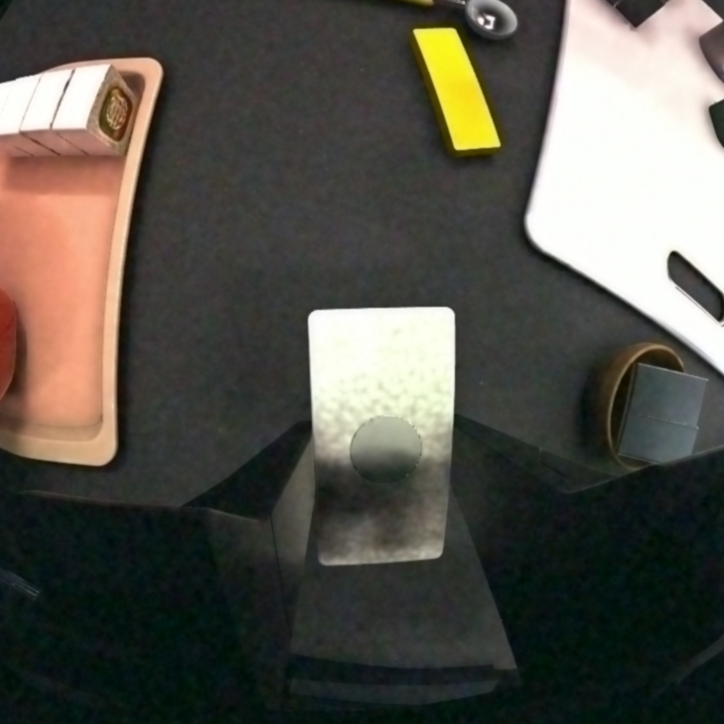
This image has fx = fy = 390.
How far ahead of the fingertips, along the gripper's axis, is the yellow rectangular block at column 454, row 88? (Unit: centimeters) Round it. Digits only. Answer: 9
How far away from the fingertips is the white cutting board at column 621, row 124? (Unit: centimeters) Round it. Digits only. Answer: 23
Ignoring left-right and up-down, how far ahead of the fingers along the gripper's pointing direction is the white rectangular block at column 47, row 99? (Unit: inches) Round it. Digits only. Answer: 2
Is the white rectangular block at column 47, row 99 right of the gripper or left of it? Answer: left
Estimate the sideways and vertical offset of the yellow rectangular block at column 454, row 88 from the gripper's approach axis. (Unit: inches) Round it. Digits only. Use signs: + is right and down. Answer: [2, -5]
